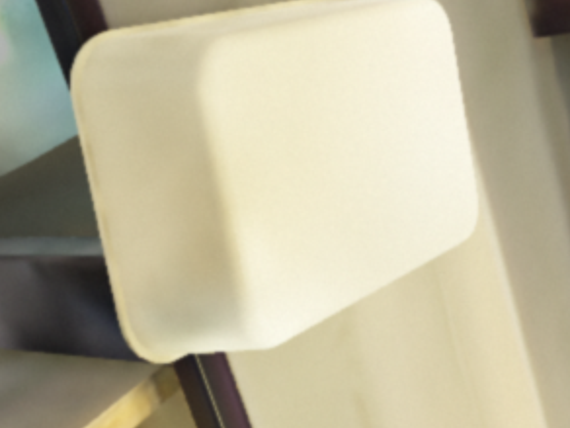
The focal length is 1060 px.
distance from camera to the surface at (299,63)? (Unit: cm) The camera sees the surface at (299,63) at a depth of 46.5 cm.
what is distance of the surface at (161,237) to the camera
(Unit: cm) From where the picture was taken, the surface at (161,237) is about 45.2 cm away.
I'd like the distance from the camera to the surface at (412,128). (Unit: cm) The surface at (412,128) appears at a camera distance of 53.5 cm.
Find the distance between the surface at (233,333) and the camera. (Unit: cm) The camera sees the surface at (233,333) at a depth of 44.7 cm.
Which of these two is further from the camera: the surface at (53,83), the surface at (332,196)? Comparing how far the surface at (53,83) and the surface at (332,196) are from the camera, the farther is the surface at (53,83).
Please report the distance between the lens and the surface at (108,106). (Unit: cm) The surface at (108,106) has a depth from the camera of 45.0 cm.
How far does the surface at (233,333) sit from the surface at (161,237)? (Unit: cm) A straight line from the surface at (161,237) to the surface at (233,333) would be 5.1 cm long.
